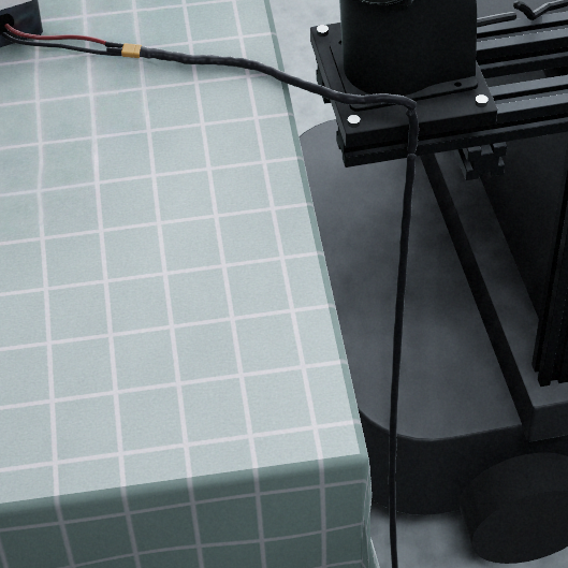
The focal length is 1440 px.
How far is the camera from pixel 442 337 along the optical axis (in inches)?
62.21

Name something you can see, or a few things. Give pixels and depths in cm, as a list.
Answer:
- cart wires [539, 12]: 111.5 cm

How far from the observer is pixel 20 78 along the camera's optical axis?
3.401 ft

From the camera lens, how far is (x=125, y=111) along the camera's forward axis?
3.315 ft

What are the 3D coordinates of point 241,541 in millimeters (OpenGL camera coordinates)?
(-25, -152, -848)

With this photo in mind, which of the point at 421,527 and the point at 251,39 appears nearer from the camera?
the point at 251,39

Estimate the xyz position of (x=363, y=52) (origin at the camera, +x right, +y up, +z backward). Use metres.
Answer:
(0.056, 0.163, -1.018)

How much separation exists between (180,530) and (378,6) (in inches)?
15.06

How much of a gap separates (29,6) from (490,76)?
35.4 cm

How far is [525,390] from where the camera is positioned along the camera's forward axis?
1463mm

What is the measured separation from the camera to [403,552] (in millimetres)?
1626

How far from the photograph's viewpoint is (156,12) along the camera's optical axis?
3.551 ft

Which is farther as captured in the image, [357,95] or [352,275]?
[352,275]

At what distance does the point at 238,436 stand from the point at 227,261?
0.136 meters

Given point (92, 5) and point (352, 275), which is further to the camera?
point (352, 275)

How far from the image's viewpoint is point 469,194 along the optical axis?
164.7 centimetres

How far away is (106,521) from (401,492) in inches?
31.23

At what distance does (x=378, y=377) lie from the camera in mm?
1547
